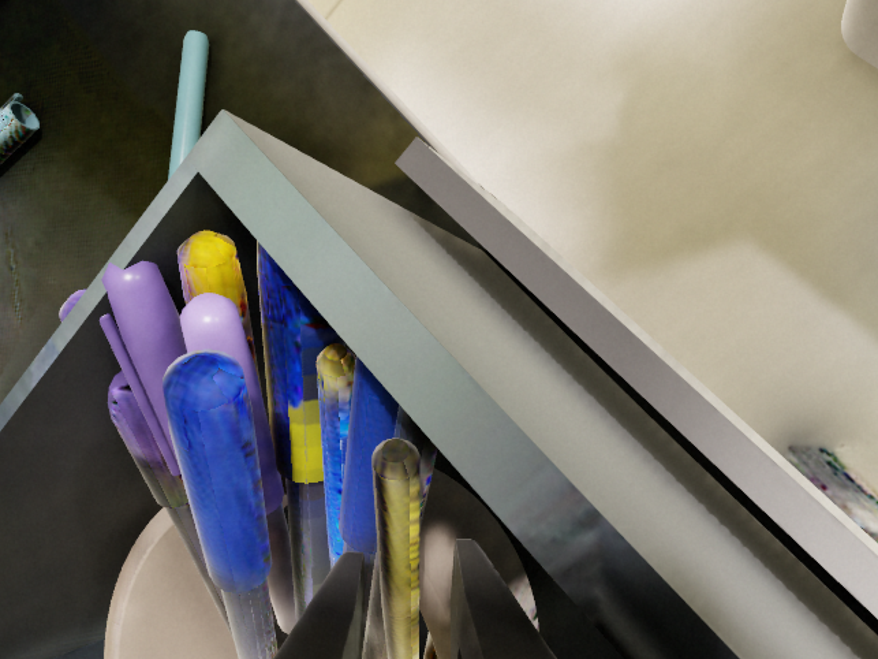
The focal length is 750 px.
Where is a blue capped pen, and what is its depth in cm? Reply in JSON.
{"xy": [232, 527], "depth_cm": 10.4}
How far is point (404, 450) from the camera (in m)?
0.090
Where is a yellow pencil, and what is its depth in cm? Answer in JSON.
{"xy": [400, 496], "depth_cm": 9.3}
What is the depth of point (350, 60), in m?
0.212
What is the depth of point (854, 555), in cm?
10.0
